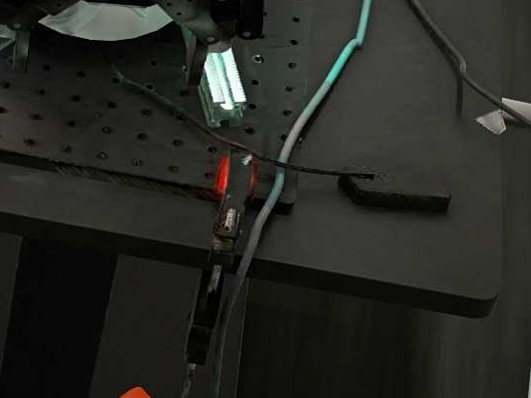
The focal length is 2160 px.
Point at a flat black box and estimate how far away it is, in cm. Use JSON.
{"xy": [376, 194], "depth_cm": 152.3}
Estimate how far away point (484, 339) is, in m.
2.77
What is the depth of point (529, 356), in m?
2.77
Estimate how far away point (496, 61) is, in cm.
166.1
